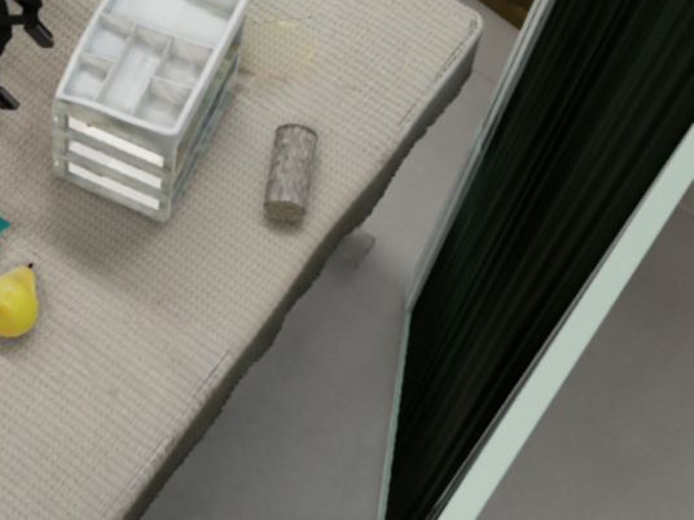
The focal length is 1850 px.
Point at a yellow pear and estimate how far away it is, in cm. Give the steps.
Location: (16, 302)
Edge pixels: (3, 274), (10, 336)
Apparent size = sqrt((10 - 3)^2 + (336 - 274)^2) = 62 px
True size ≈ 7.3 cm
Depth = focal length * true size / apparent size = 1850 * 7.3 / 62 = 217.8 cm
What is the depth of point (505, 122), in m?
2.331
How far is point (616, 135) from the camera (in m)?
1.617
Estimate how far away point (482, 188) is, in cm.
243.8
